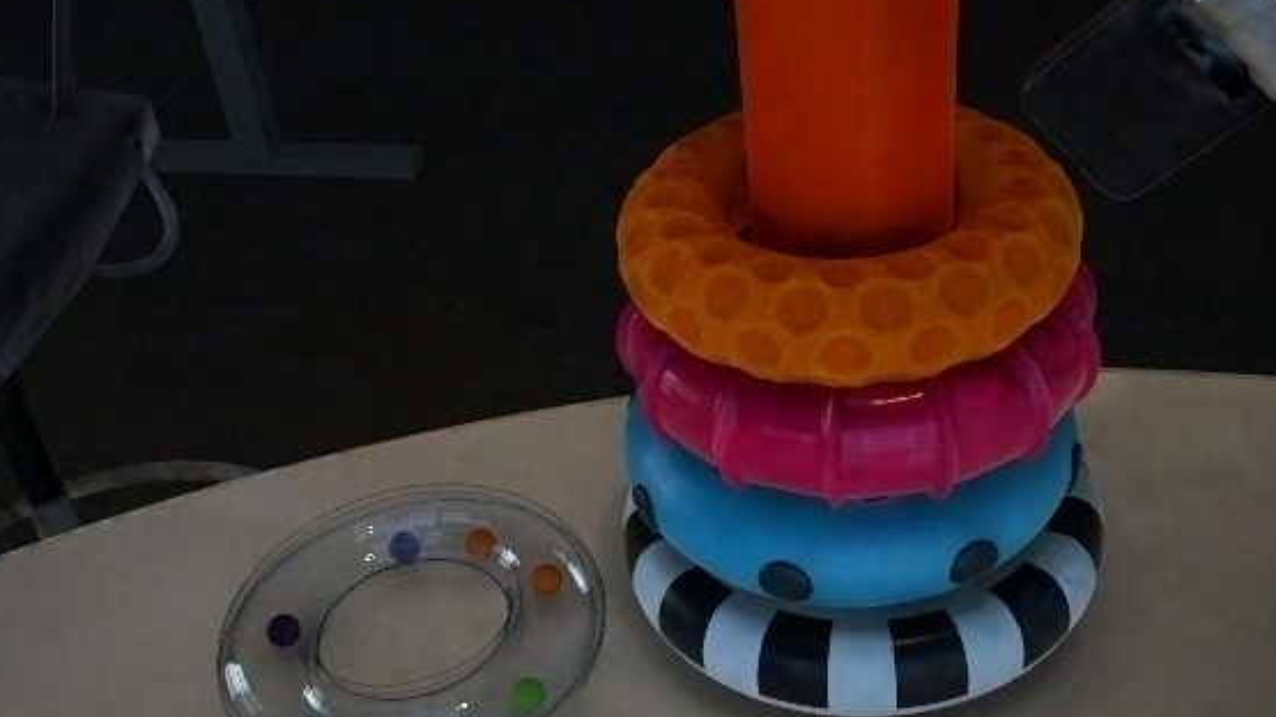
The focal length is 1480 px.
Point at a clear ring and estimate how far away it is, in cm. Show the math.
Position in the image: (559, 573)
Edges: (223, 701), (599, 576)
Span in the image = √((599 − 223)² + (701 − 576)²) = 396 px
Real span ≈ 8.1 cm
Distance = focal length × real span ÷ span in the image = 1480 × 8.1 ÷ 396 = 30.3 cm
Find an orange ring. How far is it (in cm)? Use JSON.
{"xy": [824, 325], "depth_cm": 25.0}
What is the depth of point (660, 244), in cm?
26.8
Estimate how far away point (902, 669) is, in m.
0.288
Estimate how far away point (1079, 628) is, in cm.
32.2
